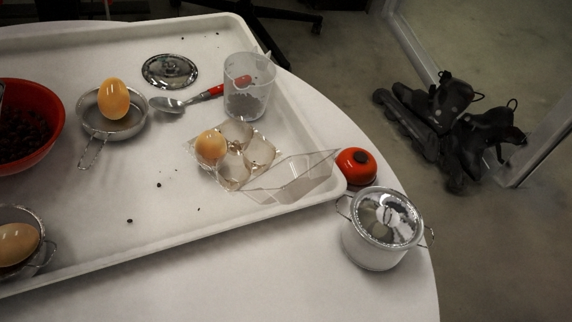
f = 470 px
Prompt: How much further from the lens than the egg carton at x=254, y=178 is the swivel chair at x=249, y=10 in millimeters? Use a full sentence.
Response: Compared with the egg carton at x=254, y=178, the swivel chair at x=249, y=10 is farther from the lens by 1347 mm.

Prompt: What's the camera's distance to the clear jug at x=258, y=71 in millimeters? Use a full sentence.
Response: Along the camera's viewing axis, the clear jug at x=258, y=71 is 751 mm out.

Prompt: How much farther from the camera is the spot at pixel x=372, y=126 than the small steel pan at x=102, y=125 in millimeters? Use a full sentence.
Response: The camera's distance to the spot at pixel x=372, y=126 is greater than its distance to the small steel pan at x=102, y=125 by 1187 mm.

Prompt: Which is more close to camera, the spot at pixel x=466, y=181 or the spot at pixel x=266, y=267? Use a full sentence.
Response: Between the spot at pixel x=466, y=181 and the spot at pixel x=266, y=267, the one that comes first in depth is the spot at pixel x=266, y=267.

Prompt: How much distance separates the camera from the spot at pixel x=122, y=185 in millimeters? Use a full sentence.
Response: Looking through the camera, the spot at pixel x=122, y=185 is about 630 mm away.

